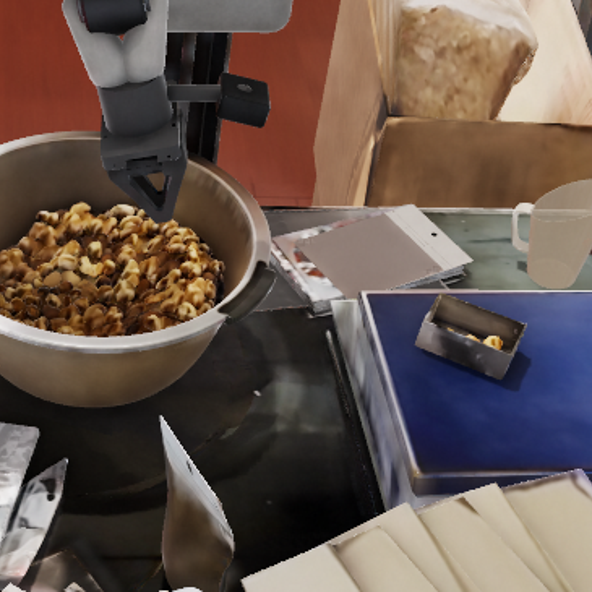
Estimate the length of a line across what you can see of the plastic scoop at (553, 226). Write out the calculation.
True size ≈ 10.5 cm
Edge pixels: (529, 277), (576, 181)
Apparent size = √((576 - 529)² + (277 - 181)²) = 107 px
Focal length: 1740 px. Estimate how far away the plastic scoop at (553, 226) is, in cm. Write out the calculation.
Distance from the camera = focal length · true size / apparent size = 1740 · 10.5 / 107 = 170.7 cm
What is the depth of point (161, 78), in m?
1.42
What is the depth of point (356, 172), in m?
2.23
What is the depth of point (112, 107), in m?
1.42
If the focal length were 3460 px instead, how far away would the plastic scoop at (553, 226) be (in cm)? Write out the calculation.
Distance from the camera = focal length · true size / apparent size = 3460 · 10.5 / 107 = 339.5 cm
